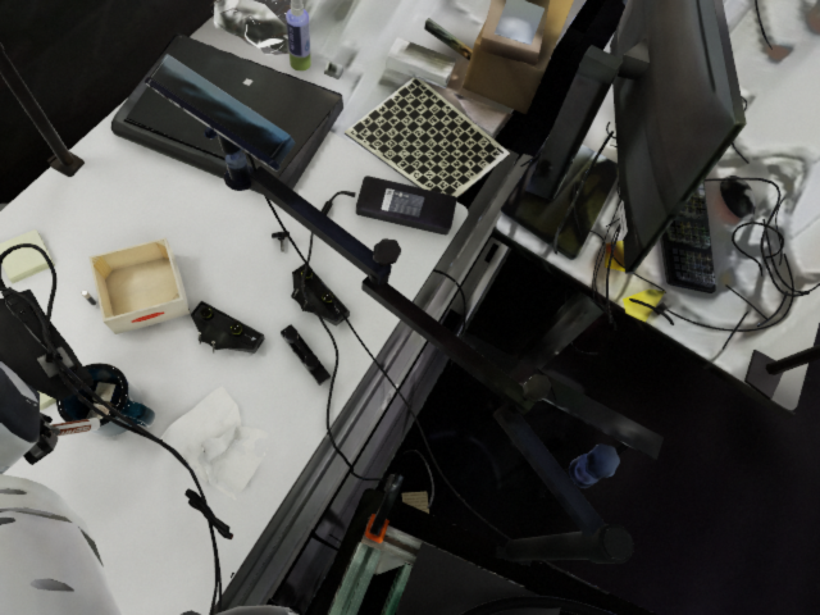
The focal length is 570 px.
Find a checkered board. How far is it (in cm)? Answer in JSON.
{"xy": [426, 153], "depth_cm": 126.7}
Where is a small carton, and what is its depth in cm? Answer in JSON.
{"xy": [519, 32], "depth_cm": 122.3}
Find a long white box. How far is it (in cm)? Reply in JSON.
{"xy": [404, 58], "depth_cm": 133.0}
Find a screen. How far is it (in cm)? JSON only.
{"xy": [677, 63], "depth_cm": 83.7}
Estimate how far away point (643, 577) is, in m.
1.710
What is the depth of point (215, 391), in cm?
100.5
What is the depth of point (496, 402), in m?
1.873
